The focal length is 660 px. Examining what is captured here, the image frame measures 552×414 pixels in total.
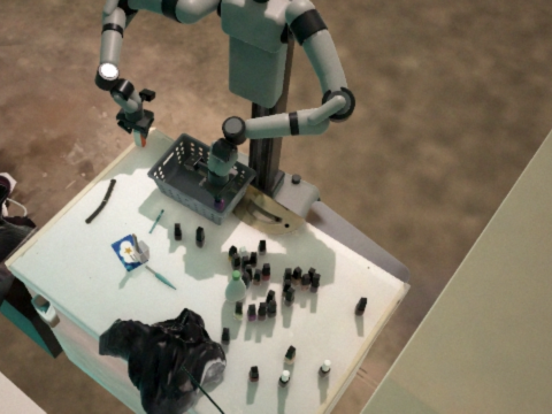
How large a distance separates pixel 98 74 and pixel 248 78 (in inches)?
18.90

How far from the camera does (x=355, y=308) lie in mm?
1864

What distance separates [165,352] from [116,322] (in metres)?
0.15

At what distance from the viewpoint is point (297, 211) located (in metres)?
2.85

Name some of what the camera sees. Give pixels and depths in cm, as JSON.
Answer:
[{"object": "curved nail file", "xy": [101, 206], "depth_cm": 200.9}, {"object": "blue card", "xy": [130, 260], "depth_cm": 192.1}, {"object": "black plastic bag", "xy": [170, 389], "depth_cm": 166.3}]

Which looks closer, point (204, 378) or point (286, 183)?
point (204, 378)

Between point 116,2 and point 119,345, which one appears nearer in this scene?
point 119,345

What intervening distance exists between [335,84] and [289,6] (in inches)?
9.57

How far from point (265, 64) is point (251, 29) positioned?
15.8 centimetres

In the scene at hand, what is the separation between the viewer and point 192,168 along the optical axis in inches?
73.38

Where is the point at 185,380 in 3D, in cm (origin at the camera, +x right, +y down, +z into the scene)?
(-23.3, 44.6, 169.2)

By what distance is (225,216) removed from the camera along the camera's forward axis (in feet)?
6.57

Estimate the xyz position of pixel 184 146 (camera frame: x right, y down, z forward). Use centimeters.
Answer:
(-28.9, -19.1, 207.5)

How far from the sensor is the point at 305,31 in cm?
172.9

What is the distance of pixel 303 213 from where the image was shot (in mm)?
2856

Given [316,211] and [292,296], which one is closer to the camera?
[292,296]

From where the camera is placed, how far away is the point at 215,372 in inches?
67.92

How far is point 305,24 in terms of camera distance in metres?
1.73
